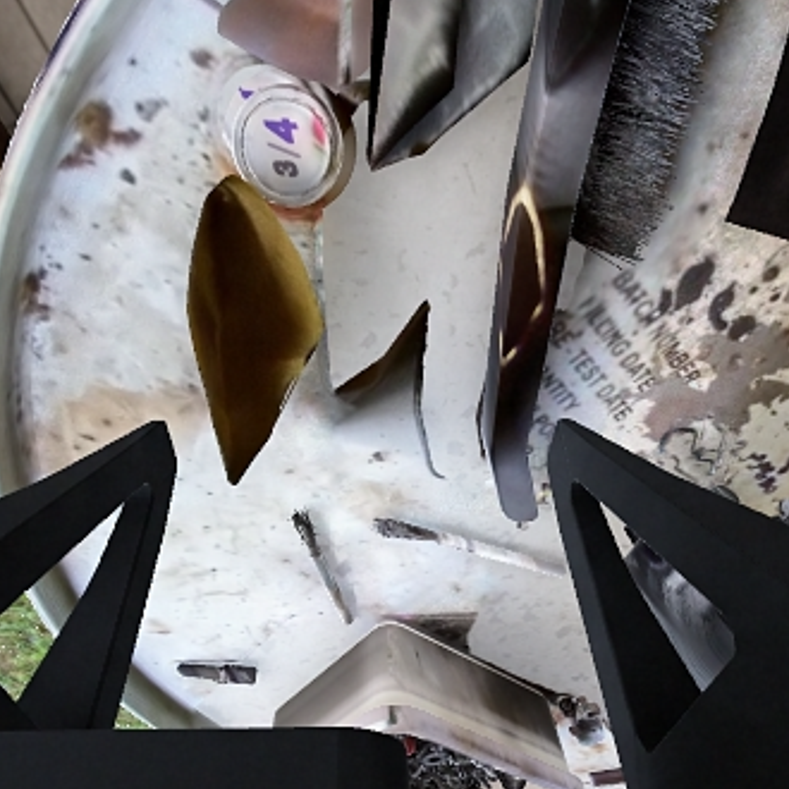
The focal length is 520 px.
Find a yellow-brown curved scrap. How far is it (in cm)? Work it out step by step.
Pixel: (240, 340)
Endpoints: (220, 179), (279, 417)
Apparent size = sqrt((279 - 220)^2 + (417 - 179)^2) = 245 px
Physical size: about 7.7 cm
Depth = focal length * physical size / apparent size = 520 * 7.7 / 245 = 16.3 cm
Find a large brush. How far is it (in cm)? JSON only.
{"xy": [615, 84], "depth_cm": 13.3}
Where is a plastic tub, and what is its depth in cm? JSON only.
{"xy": [395, 663], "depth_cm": 25.9}
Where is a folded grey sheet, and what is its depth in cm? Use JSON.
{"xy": [462, 39], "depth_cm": 13.9}
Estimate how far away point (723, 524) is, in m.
0.07
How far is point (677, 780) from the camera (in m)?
0.08
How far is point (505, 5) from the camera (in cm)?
13.5
